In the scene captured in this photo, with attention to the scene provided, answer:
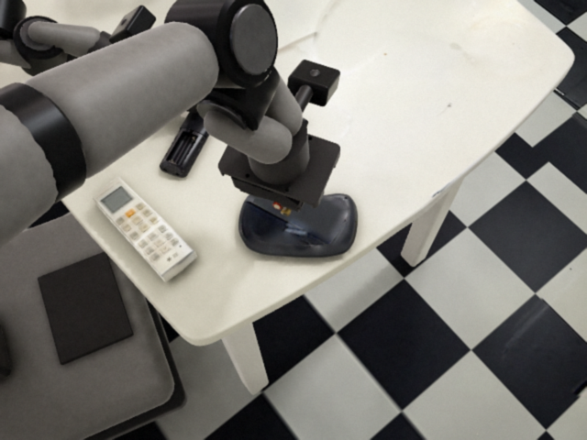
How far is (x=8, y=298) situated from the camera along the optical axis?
4.042 feet

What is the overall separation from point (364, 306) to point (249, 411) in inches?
14.10

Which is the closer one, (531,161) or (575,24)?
(531,161)

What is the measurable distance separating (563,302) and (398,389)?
45.5 cm

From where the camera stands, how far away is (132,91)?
33.1cm

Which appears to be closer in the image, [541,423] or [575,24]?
[541,423]

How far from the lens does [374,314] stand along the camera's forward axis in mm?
1416

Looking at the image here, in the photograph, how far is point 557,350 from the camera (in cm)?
137.3

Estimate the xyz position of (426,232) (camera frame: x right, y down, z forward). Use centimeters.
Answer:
(28.7, 2.7, 128.4)

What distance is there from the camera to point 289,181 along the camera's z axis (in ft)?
1.804

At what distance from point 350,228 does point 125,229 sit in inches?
10.15

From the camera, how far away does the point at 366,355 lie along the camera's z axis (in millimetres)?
1375

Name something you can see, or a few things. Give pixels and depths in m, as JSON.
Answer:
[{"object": "white air conditioner remote", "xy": [165, 255], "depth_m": 0.667}, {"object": "black remote control", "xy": [186, 158], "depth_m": 0.730}]

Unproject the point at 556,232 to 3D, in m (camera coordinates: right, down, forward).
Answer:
(0.661, 0.031, 1.501)

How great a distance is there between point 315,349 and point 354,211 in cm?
75.2

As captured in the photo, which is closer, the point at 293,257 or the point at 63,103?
the point at 63,103

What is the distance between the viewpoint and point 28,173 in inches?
11.15

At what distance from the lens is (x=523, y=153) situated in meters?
1.602
